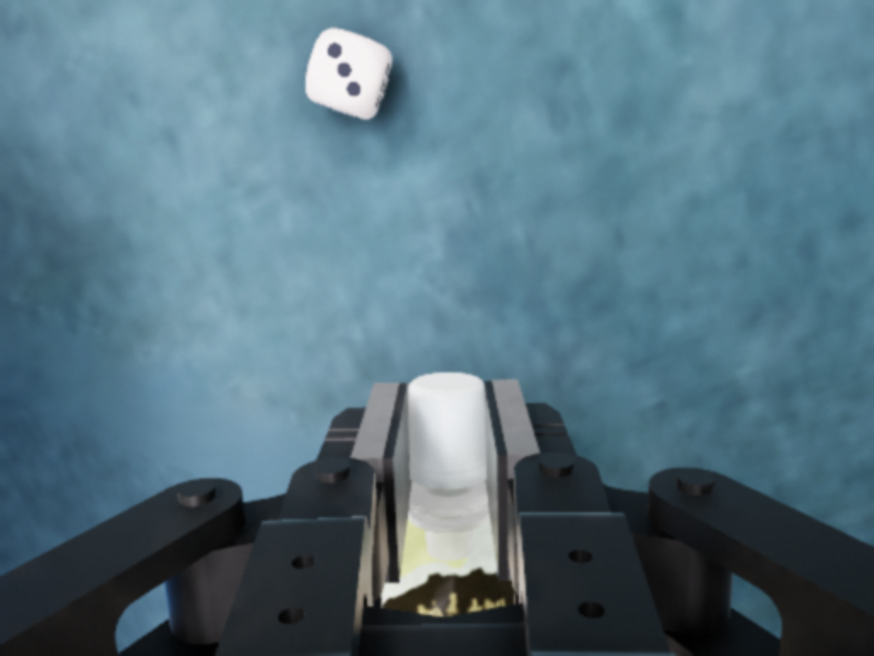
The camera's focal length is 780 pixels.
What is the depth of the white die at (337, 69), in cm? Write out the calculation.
Real size ≈ 1.9 cm
Endpoints: (309, 60), (385, 85)
Size in the image = sqrt((385 - 309)^2 + (85 - 60)^2) = 80 px
Depth = focal length * real size / size in the image = 780 * 1.9 / 80 = 18.5 cm
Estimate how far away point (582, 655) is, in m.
0.065
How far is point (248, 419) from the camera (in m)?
0.223
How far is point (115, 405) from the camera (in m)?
0.223
